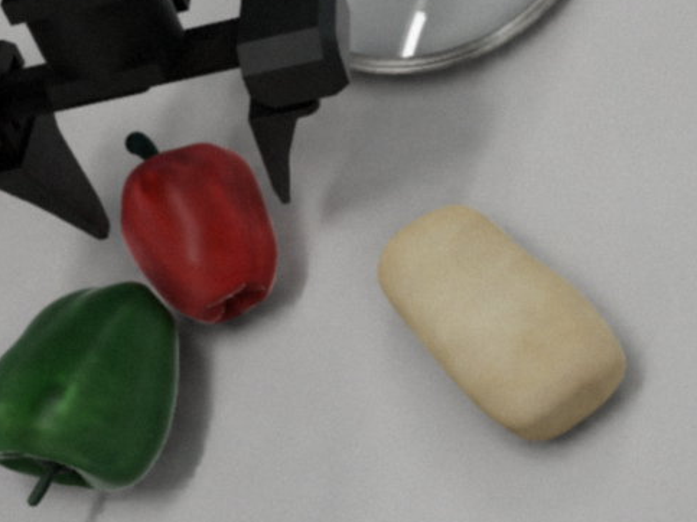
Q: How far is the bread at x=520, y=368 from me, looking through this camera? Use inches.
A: 20.6
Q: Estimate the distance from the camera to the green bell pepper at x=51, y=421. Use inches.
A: 21.4
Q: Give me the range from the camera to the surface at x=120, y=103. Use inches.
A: 27.3
